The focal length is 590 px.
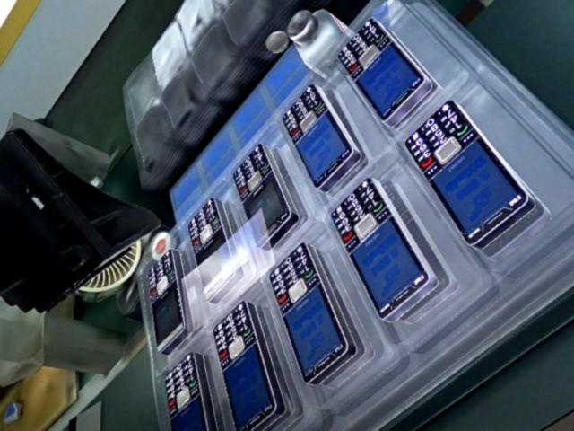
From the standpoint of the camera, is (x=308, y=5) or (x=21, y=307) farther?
(x=308, y=5)

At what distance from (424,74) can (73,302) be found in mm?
775

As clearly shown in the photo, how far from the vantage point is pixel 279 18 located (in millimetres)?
796

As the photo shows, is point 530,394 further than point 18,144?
Yes

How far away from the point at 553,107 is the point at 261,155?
10.99 inches

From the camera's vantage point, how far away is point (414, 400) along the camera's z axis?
1.495 feet

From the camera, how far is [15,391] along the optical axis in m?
1.09

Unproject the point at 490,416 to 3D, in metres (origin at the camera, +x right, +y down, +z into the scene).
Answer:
(0.153, 0.151, 0.448)

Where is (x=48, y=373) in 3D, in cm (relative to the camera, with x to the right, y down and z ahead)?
(-40.5, 26.9, 101.0)

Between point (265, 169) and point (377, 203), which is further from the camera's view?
point (265, 169)

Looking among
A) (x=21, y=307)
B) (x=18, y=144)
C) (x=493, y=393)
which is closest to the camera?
(x=18, y=144)

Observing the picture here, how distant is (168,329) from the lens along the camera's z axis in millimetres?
632

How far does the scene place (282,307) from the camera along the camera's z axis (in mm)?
516

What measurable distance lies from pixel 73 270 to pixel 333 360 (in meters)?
0.20

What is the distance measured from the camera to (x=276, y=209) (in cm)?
56.8

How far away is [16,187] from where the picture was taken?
14.11 inches

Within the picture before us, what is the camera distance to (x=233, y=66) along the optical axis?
836 mm

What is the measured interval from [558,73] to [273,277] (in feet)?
0.99

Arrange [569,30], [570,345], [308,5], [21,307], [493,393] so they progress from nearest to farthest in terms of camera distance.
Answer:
[21,307], [570,345], [493,393], [569,30], [308,5]

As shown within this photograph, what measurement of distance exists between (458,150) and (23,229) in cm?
30.1

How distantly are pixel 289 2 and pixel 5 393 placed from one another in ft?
2.88

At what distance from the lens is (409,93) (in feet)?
1.62

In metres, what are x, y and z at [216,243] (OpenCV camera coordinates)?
(-0.074, 0.030, 0.623)
